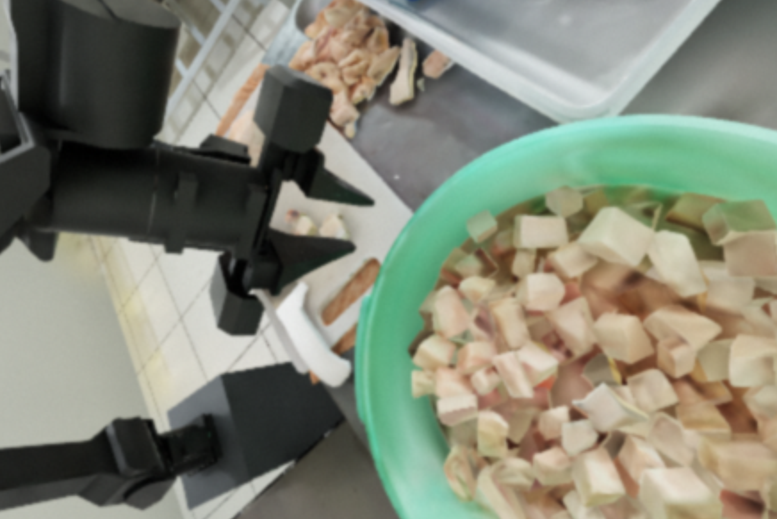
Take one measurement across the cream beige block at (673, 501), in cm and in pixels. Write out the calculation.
Actual size ≈ 3.1 cm
Edge pixels: (655, 518), (700, 479)
Size in pixels = √((700 − 655)² + (518 − 479)²) = 60 px
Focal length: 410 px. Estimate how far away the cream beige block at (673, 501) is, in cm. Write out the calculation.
Distance = focal length × actual size / size in pixels = 410 × 3.1 / 60 = 21.2 cm
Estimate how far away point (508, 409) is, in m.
0.277
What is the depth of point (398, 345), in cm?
31.6
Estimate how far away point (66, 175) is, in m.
0.205
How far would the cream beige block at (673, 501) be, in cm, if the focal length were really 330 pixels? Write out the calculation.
Distance = focal length × actual size / size in pixels = 330 × 3.1 / 60 = 17.1 cm
